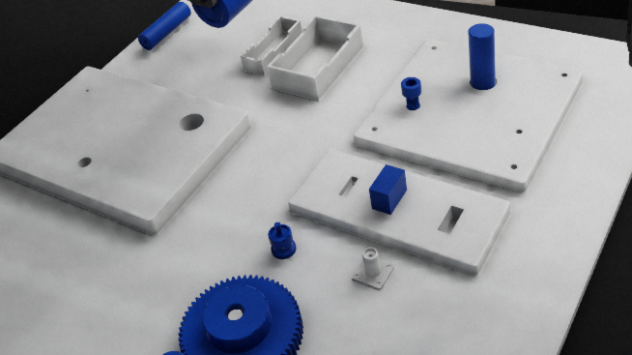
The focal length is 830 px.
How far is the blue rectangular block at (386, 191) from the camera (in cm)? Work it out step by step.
Physical size ~ 2.7 cm
Edges: (375, 209), (401, 169)
Size in pixels = sqrt((401 - 375)**2 + (209 - 169)**2) = 48 px
Depth = focal length * physical size / size in pixels = 830 * 2.7 / 48 = 46.7 cm
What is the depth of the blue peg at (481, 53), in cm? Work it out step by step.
Physical size ~ 4.4 cm
Edges: (481, 23), (482, 89)
Size in pixels = sqrt((482 - 481)**2 + (89 - 23)**2) = 66 px
Depth = focal length * physical size / size in pixels = 830 * 4.4 / 66 = 55.3 cm
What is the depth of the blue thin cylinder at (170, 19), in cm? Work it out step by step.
Physical size ~ 5.1 cm
Edges: (141, 45), (187, 5)
Size in pixels = sqrt((187 - 141)**2 + (45 - 5)**2) = 61 px
Depth = focal length * physical size / size in pixels = 830 * 5.1 / 61 = 69.4 cm
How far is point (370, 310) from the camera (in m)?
0.426
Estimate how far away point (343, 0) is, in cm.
66.0
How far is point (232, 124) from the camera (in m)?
0.540
